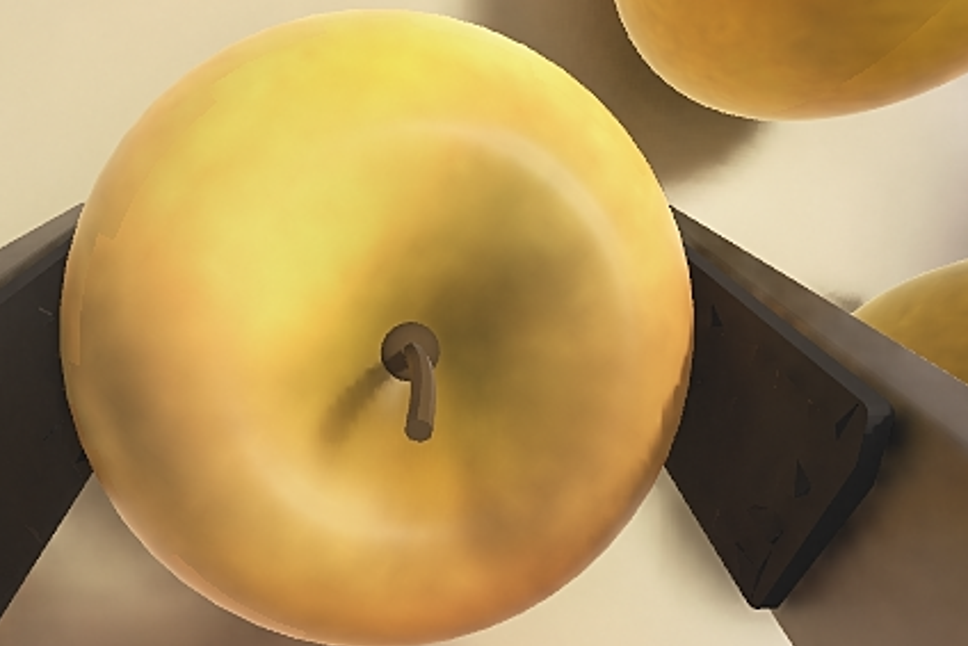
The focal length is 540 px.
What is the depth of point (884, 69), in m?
0.08
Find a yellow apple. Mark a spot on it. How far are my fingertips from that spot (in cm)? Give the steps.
Where the fingertips would meet: pixel (383, 289), depth ≈ 7.9 cm
Yellow apple: pixel (453, 366), depth ≈ 5.4 cm
Ahead = object depth − fingertip depth = 5.4 − 7.9 = -2.5 cm
Right of the fingertips ≈ 0.8 cm
Down from the fingertips ≈ 1.0 cm
Total distance = √(ahead² + right² + down²) = √((-2.5)² + 0.8² + 1.0²) = 2.8 cm
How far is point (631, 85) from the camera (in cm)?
12.7
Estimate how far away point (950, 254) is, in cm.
14.6
